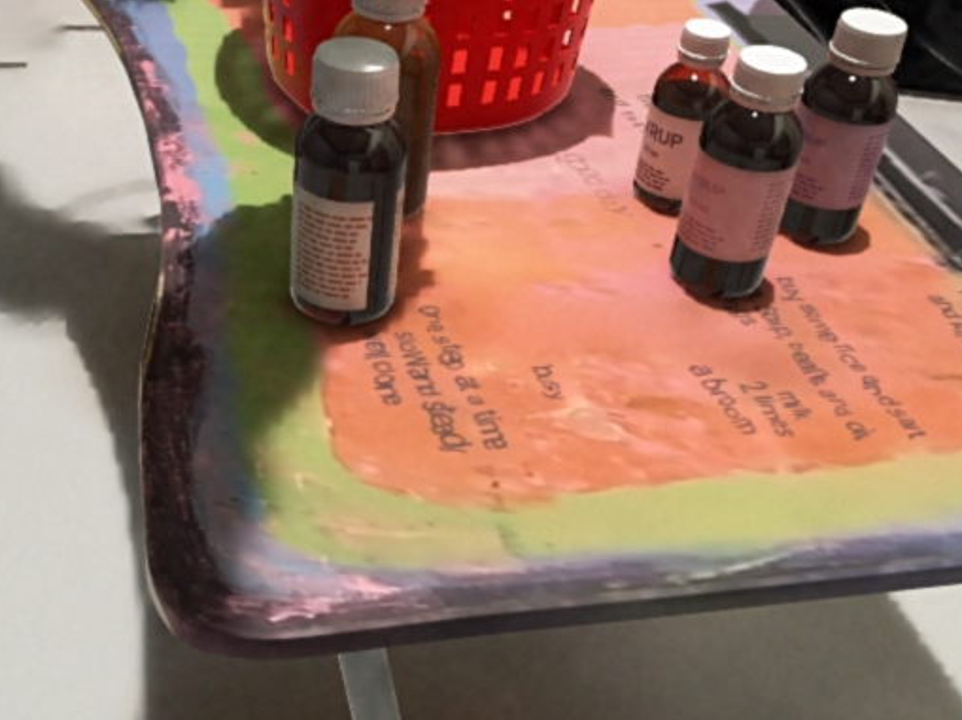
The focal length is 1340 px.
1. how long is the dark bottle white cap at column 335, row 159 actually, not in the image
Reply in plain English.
Taking its longest dimension, the dark bottle white cap at column 335, row 159 measures about 8.2 centimeters.
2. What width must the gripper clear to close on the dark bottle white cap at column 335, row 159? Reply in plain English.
Side to side, the width of the dark bottle white cap at column 335, row 159 is about 4.2 centimeters.
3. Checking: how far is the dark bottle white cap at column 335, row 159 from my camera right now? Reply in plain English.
From the look of it, the dark bottle white cap at column 335, row 159 is 50.4 centimeters from the camera.
